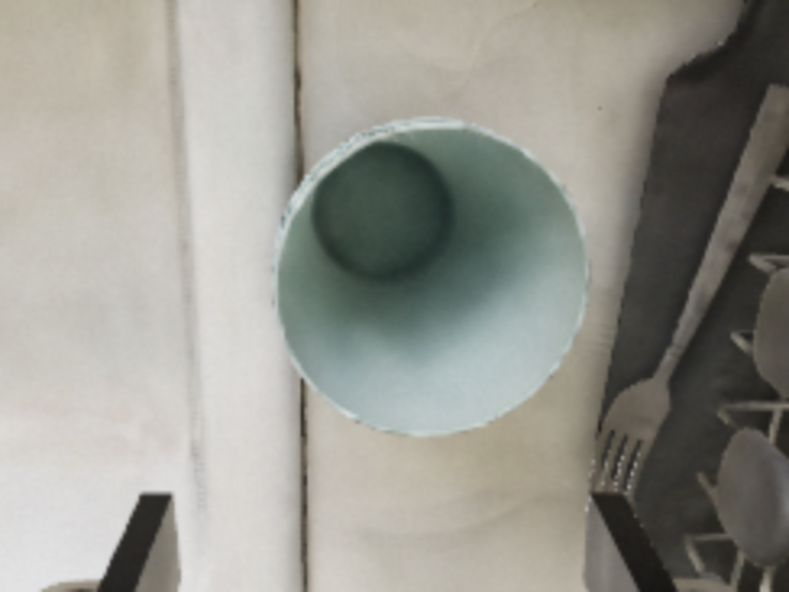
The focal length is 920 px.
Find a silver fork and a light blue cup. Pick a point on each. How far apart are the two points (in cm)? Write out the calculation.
Silver fork: at (648, 405), depth ≈ 40.4 cm
Light blue cup: at (457, 312), depth ≈ 32.8 cm
Difference in the image plane ≈ 9.8 cm
Depth difference = 40.4 - 32.8 = 7.6 cm
Straight-line distance = √(difference in the image plane² + depth difference²) = √(9.8² + 7.6²) = 12.4 cm
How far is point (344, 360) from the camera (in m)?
0.29
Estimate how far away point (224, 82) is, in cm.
34.7
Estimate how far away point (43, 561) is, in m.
0.50
